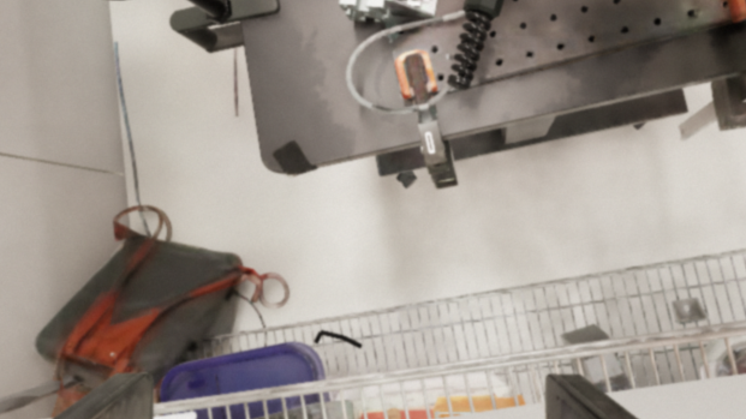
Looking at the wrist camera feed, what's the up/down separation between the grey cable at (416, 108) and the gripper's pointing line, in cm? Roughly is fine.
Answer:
up by 12
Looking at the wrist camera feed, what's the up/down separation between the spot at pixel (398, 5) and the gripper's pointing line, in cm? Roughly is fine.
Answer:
up by 21
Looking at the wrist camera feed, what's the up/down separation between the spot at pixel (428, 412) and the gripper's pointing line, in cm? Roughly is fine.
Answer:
down by 15
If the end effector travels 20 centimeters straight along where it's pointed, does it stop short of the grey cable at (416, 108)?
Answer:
yes
